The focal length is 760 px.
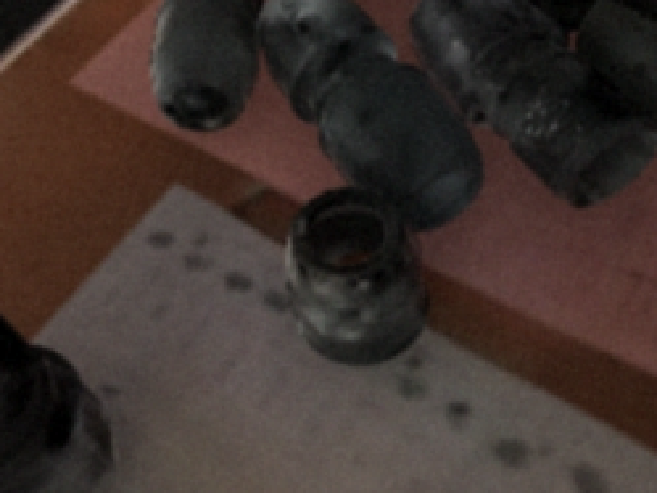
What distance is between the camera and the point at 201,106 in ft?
1.053

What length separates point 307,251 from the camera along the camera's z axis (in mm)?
226

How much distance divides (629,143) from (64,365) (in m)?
0.197

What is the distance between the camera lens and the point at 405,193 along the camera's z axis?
9.75 inches

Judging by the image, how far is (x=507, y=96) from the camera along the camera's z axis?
0.872 ft

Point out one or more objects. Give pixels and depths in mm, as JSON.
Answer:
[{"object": "pipe fitting", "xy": [11, 425], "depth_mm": 181}]

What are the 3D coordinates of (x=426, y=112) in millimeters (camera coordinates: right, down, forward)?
(31, -45, 252)

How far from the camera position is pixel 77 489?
0.702ft

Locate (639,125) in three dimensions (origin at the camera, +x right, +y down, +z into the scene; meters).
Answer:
(0.094, -0.038, 0.244)

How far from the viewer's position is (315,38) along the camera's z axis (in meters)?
0.278

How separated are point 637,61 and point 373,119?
0.091 m

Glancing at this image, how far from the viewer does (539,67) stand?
26.2 cm

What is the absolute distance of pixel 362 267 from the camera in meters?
0.221
